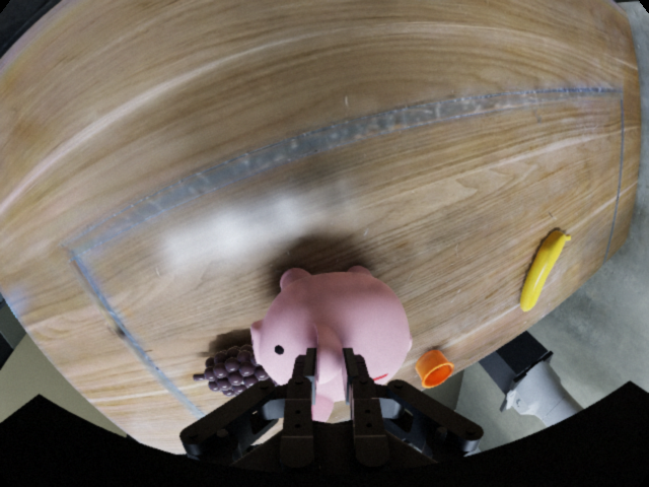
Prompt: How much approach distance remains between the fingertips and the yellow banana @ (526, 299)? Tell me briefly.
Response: 0.205 metres more.

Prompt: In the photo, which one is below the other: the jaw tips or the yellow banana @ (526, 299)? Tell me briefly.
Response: The jaw tips appear below the yellow banana @ (526, 299) in the photo.

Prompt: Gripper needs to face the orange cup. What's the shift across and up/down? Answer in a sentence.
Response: That's 0.176 metres right and 0.171 metres down.

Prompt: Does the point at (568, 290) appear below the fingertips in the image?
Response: No.

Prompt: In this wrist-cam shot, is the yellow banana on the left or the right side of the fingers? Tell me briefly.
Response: right

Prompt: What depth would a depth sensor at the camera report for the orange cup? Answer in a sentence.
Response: That's 0.399 metres.

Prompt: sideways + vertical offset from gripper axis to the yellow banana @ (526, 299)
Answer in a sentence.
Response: Go 0.349 metres right and 0.044 metres down.

